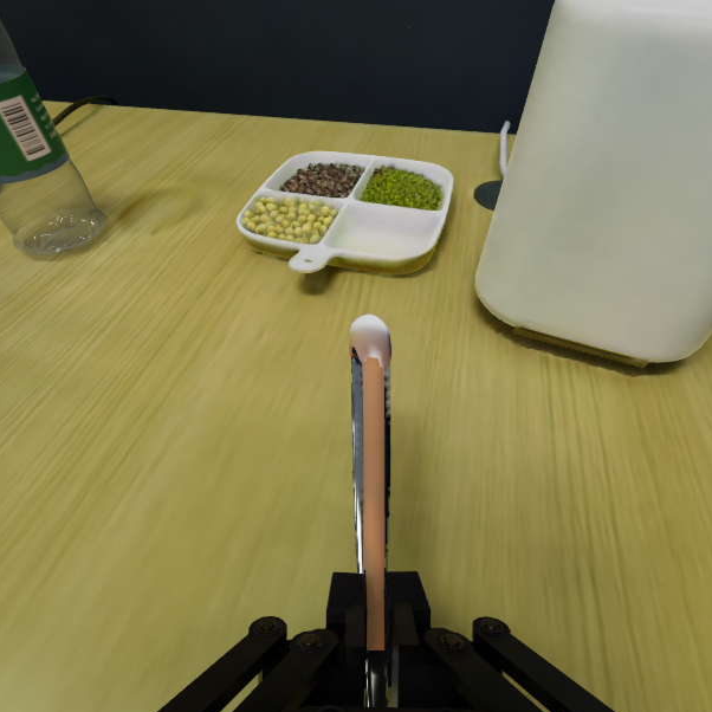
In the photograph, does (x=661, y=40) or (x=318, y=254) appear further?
(x=318, y=254)

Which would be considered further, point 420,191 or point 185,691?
point 420,191

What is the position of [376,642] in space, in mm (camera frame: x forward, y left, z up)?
(102, -5, -70)

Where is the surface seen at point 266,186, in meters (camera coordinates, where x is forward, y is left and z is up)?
(0.364, 0.079, 0.151)

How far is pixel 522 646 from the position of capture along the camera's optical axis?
3.10 inches

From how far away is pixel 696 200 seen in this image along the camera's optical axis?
0.166m

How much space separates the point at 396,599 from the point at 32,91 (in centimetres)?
36.7

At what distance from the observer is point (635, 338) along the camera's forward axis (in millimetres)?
220

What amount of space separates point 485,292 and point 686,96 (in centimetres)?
12.6

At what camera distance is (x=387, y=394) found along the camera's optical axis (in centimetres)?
14.1

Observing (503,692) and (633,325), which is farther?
(633,325)

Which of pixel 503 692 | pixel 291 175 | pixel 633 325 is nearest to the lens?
pixel 503 692

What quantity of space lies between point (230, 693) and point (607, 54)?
214 mm

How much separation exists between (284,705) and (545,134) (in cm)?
21.0

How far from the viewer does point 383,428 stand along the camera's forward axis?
13.3 cm

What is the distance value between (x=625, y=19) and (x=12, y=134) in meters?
0.340

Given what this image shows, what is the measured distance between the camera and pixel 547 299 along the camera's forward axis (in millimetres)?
224

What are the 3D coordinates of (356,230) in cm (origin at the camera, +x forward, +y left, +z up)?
(34.1, -0.1, 10.5)

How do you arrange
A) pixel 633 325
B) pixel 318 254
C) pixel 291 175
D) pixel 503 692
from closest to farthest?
pixel 503 692
pixel 633 325
pixel 318 254
pixel 291 175

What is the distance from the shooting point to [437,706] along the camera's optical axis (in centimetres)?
7.8

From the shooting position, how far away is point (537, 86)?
0.582ft

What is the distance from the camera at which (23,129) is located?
269mm
